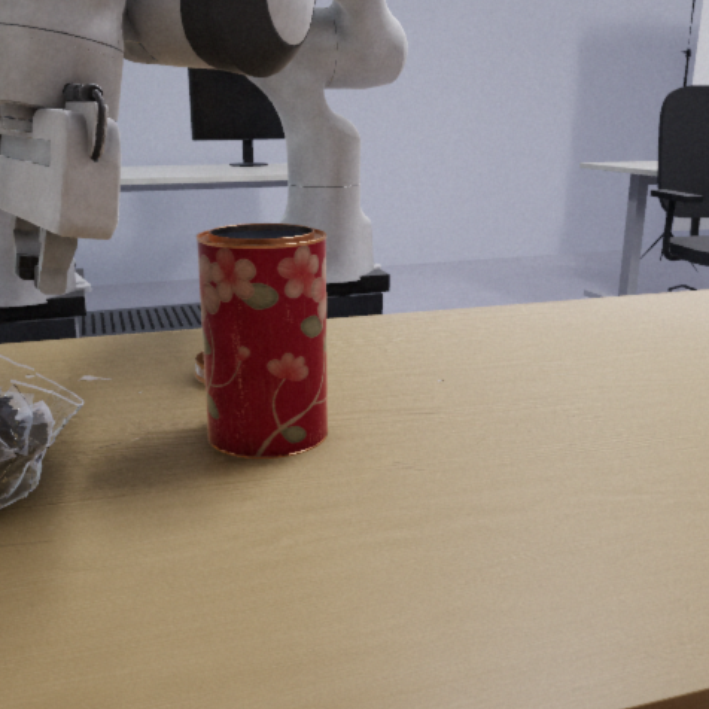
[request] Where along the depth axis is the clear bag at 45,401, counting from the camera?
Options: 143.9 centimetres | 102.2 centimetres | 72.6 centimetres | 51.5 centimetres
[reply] 51.5 centimetres
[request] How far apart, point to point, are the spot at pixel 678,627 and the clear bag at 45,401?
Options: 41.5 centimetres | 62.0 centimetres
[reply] 41.5 centimetres
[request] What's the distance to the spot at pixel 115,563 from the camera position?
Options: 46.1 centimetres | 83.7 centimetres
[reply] 46.1 centimetres
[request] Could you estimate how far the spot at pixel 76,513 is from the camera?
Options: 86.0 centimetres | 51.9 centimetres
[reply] 51.9 centimetres
